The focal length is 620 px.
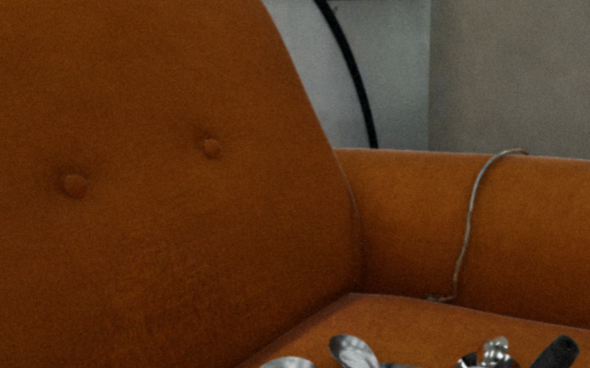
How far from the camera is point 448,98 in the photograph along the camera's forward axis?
3.189 feet

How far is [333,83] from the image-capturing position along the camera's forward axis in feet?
4.13

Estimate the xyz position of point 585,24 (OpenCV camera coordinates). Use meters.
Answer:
(0.398, -0.218, 0.831)

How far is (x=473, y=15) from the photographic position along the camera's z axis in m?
0.92

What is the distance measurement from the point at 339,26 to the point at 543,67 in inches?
19.64

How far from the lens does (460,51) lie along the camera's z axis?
94.3 cm

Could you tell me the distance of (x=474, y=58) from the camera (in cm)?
93.3

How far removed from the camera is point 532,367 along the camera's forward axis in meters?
0.49

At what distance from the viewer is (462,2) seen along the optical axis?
925mm

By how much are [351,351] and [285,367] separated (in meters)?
0.07

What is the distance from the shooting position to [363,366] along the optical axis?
2.021 feet

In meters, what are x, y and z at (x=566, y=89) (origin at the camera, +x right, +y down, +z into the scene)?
(0.388, -0.135, 0.864)

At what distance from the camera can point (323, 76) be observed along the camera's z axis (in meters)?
1.24

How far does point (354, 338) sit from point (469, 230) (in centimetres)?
21.4

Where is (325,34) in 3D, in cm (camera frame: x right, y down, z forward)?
(6.2, -29.4, 124.1)
